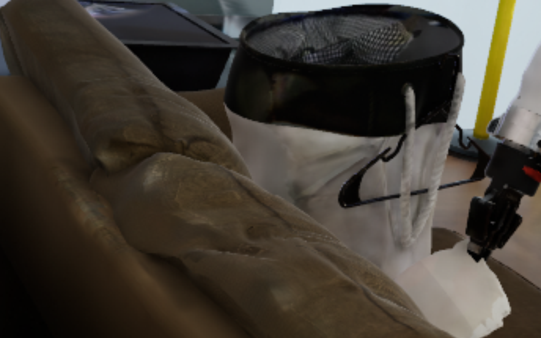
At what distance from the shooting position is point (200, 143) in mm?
1522

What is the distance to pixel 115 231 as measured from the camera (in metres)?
1.345

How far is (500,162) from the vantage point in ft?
5.473

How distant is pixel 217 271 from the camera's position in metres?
1.199

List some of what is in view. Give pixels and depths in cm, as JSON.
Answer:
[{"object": "couch", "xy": [296, 268], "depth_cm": 118.7}]

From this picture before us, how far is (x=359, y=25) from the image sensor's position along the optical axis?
208.1cm

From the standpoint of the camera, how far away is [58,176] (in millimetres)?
1487

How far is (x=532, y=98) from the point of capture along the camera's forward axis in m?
1.657

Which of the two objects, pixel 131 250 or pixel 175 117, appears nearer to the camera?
pixel 131 250

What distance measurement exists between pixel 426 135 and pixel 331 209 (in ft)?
0.663

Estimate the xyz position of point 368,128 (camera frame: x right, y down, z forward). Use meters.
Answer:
(0.141, -0.059, 1.767)

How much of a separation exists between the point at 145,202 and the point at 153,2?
1250 mm

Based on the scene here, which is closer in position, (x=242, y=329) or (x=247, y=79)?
(x=242, y=329)

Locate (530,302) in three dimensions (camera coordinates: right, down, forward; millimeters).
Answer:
(440, 226, 2103)

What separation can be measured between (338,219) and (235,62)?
0.284 metres

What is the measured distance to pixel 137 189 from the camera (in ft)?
4.571

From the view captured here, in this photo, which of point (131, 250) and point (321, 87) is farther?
point (321, 87)

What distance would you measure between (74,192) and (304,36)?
628 millimetres
